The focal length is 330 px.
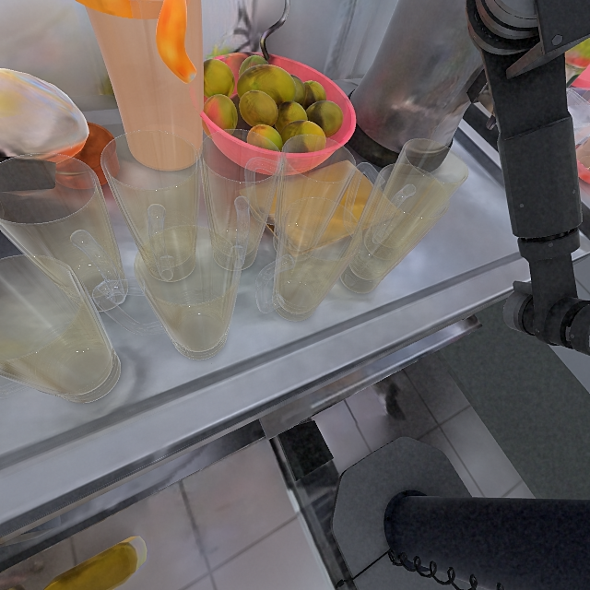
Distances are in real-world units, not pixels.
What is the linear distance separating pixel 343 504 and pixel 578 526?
0.684 metres

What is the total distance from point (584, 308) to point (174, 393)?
44.5 cm

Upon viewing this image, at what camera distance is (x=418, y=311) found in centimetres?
46.8

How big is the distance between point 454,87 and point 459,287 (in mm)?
314

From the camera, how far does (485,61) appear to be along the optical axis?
30.6cm

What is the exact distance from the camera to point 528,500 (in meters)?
0.657

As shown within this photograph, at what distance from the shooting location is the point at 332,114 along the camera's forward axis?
559 millimetres

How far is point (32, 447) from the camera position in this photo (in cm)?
31.6

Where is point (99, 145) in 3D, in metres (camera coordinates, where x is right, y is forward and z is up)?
(-0.307, 0.516, 0.235)

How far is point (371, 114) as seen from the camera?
591mm

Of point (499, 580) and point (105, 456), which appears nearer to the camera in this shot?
point (105, 456)

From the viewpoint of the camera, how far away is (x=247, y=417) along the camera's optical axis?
35.2 cm

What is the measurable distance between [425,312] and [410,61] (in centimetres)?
38.6

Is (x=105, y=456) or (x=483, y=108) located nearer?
(x=105, y=456)

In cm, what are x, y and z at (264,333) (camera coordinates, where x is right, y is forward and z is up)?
(-4.0, 42.3, -4.9)

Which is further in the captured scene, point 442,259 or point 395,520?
point 395,520

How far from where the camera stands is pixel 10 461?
1.006 feet
